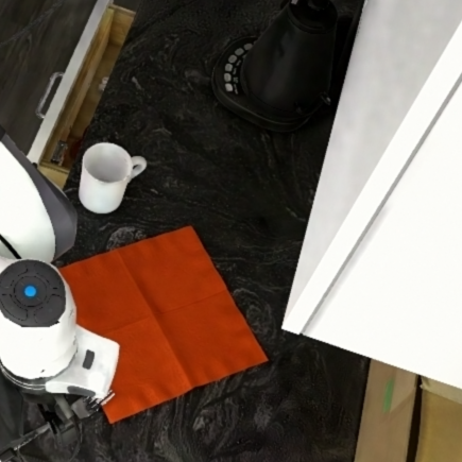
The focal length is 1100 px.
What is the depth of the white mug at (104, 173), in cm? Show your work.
True size ≈ 10.3 cm
Endpoints: (83, 204), (123, 148)
Size in pixels = √((123 - 83)² + (204 - 148)²) = 69 px
Depth = focal length · true size / size in pixels = 1100 · 10.3 / 69 = 164.2 cm
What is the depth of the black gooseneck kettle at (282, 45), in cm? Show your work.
True size ≈ 13.0 cm
Endpoints: (254, 43), (333, 50)
Size in pixels = √((333 - 254)² + (50 - 43)²) = 79 px
Depth = focal length · true size / size in pixels = 1100 · 13.0 / 79 = 181.0 cm
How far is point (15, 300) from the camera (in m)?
1.06
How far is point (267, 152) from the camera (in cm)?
175.4
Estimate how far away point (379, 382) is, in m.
1.51
